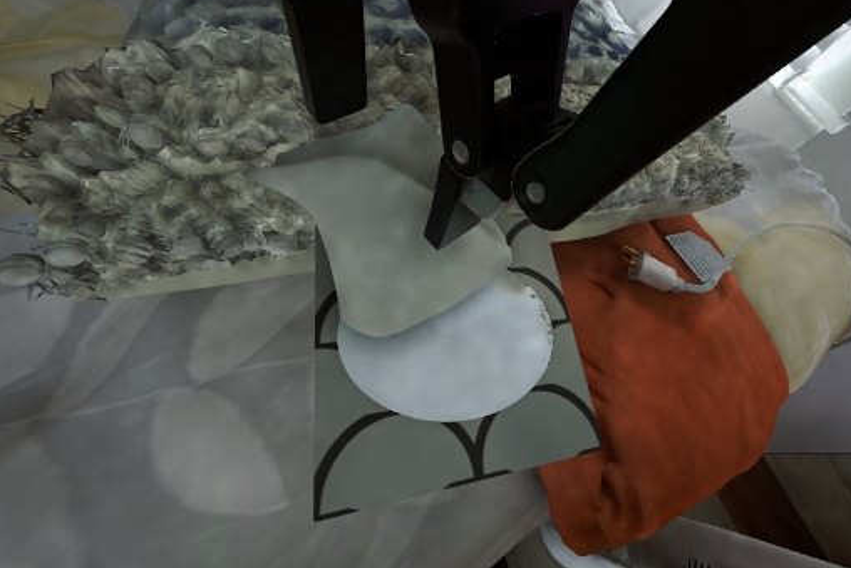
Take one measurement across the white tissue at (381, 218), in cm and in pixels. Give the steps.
Physical span ≈ 7.9 cm
Endpoints: (328, 137), (443, 311)
Span in the image = √((443 − 328)² + (311 − 137)²) = 209 px
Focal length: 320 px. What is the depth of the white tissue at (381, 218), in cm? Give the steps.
Depth = focal length × physical span ÷ span in the image = 320 × 7.9 ÷ 209 = 12.1 cm
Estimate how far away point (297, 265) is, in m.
0.178
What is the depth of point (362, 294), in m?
0.118
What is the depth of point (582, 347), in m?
0.271
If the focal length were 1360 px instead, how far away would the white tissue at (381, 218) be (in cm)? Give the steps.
Depth = focal length × physical span ÷ span in the image = 1360 × 7.9 ÷ 209 = 51.4 cm
